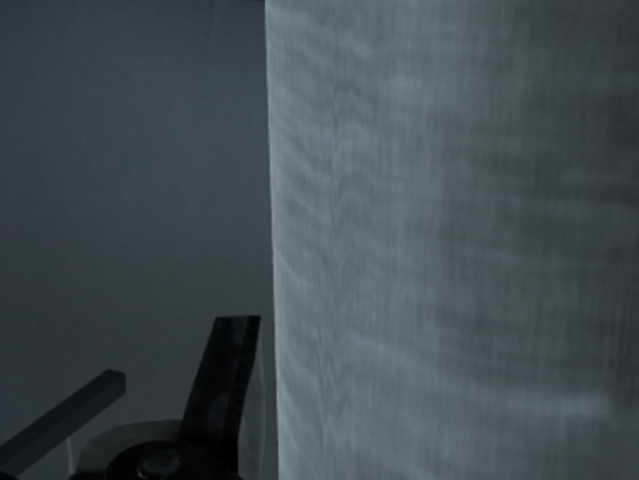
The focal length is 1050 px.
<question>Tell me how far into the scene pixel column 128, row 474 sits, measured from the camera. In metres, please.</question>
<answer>0.111m or so.</answer>
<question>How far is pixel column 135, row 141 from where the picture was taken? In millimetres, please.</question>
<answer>About 1737mm from the camera.</answer>
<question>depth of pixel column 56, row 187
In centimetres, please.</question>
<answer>Roughly 185.6cm from the viewpoint.</answer>
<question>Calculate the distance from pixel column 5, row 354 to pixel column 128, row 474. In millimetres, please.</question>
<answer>Close to 2035mm.</answer>
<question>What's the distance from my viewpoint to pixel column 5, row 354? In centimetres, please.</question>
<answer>The camera is 204.9cm from pixel column 5, row 354.</answer>
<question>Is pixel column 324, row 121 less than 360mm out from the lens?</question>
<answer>yes</answer>
